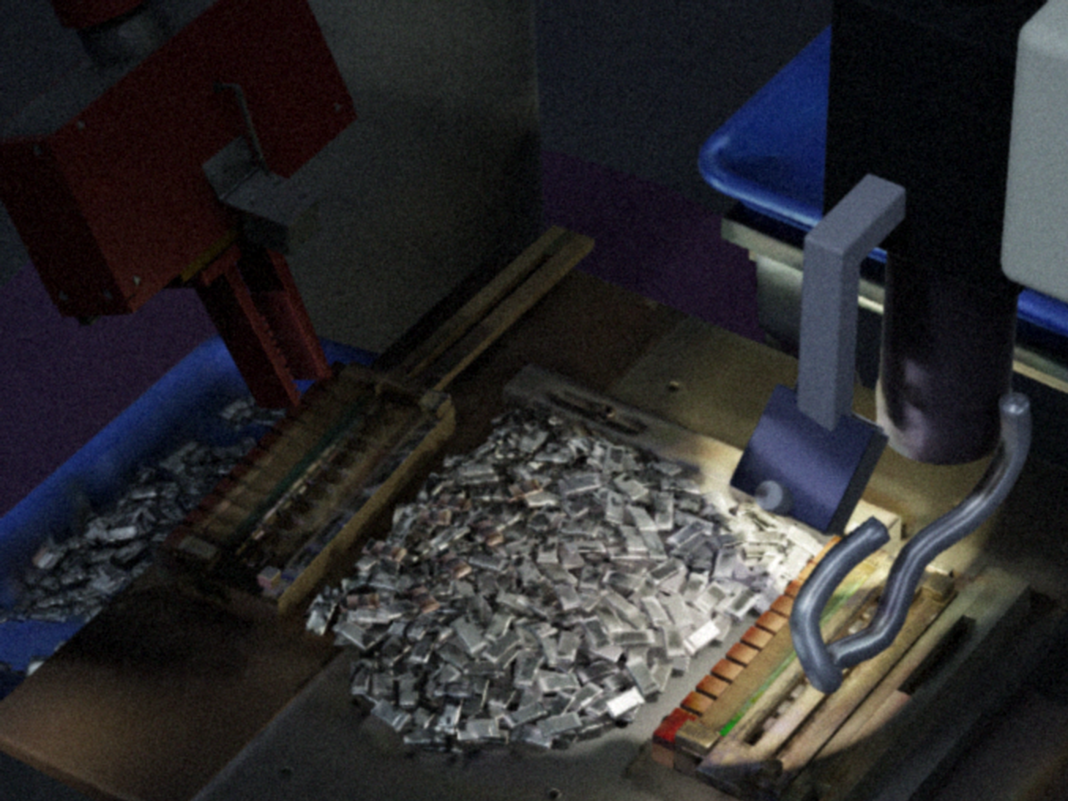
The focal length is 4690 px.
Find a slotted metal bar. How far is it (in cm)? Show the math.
Pixel: (934, 664)
Opposite edges: (831, 738), (881, 781)
Span in the image = sqrt((881 - 831)^2 + (781 - 738)^2) = 66 px
Physical span: about 2.8 cm
Depth = focal length * physical span / span in the image = 4690 * 2.8 / 66 = 199.0 cm
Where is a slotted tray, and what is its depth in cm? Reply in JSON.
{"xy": [346, 418], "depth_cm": 207.5}
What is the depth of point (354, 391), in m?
2.09
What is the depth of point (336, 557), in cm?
202.5
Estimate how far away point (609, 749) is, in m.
1.95
